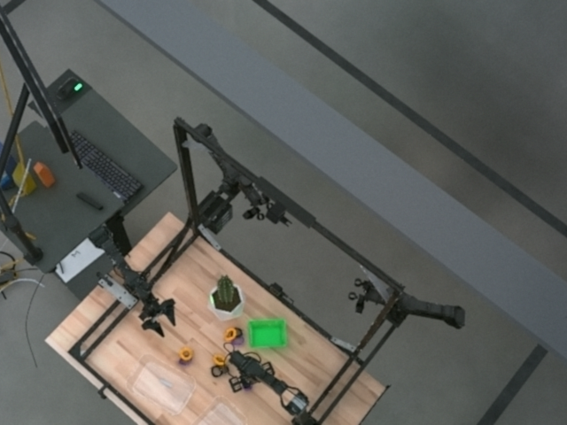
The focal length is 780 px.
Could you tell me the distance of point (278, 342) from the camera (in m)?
3.35

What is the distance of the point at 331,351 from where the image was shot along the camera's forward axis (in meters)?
3.35

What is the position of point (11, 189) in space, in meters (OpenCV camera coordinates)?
(-1.184, -0.102, 3.395)

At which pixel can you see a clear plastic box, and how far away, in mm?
(174, 400), 3229 mm

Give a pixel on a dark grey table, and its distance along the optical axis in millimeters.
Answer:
[76, 190], 3409 millimeters

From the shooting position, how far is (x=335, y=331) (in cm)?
425.2

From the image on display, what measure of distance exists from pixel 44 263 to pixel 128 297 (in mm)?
378

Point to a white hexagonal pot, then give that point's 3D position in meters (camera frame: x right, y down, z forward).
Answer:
[231, 298], at (-0.213, 0.355, 3.224)

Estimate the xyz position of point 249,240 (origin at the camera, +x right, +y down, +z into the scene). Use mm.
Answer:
(-192, 157, 4421)

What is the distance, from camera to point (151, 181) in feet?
11.65

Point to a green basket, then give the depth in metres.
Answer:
[260,335], 3.352 metres

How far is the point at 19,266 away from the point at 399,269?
2.10 meters

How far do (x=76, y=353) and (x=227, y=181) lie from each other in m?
0.97

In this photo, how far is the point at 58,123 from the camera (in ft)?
9.21

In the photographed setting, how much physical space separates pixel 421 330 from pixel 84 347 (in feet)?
6.14

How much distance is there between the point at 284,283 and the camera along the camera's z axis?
433.7cm

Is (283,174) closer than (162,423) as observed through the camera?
No

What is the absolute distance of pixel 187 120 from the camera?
4682 millimetres

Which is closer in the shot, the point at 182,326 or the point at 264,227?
the point at 182,326

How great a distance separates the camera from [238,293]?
10.780 feet

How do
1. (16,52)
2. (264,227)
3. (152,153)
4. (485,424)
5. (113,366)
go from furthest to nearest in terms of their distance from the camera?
(264,227) > (485,424) > (152,153) > (113,366) > (16,52)
